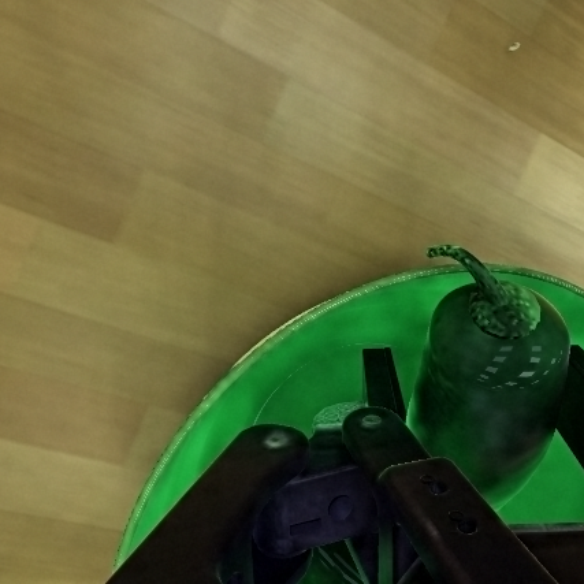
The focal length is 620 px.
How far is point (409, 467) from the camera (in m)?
0.097
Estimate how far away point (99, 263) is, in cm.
17.4
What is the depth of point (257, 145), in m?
0.184
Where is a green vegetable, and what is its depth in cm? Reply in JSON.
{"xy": [482, 357], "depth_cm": 12.4}
